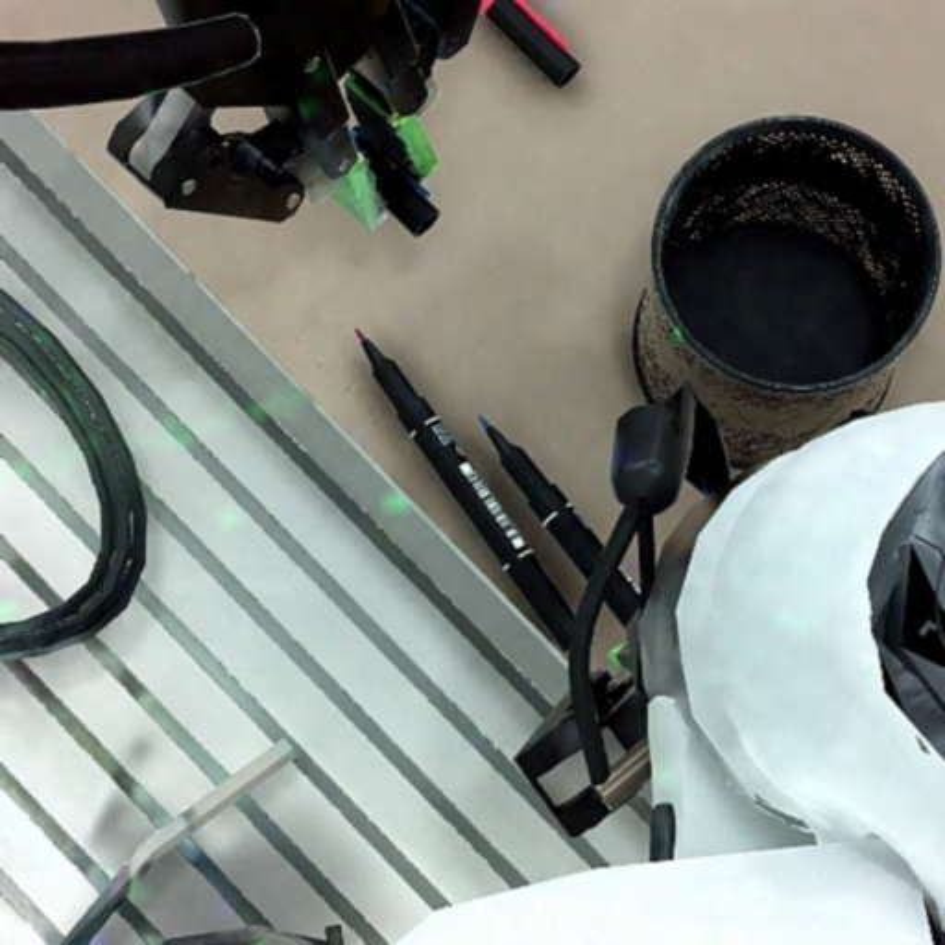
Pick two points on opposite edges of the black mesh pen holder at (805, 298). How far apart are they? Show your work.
Actual span ≈ 7.9 cm
Edge pixels: (653, 224), (902, 355)
Span in pixels = √((902 - 653)² + (355 - 224)²) = 281 px
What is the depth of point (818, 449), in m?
0.59
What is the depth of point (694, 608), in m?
0.64
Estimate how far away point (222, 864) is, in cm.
104.2
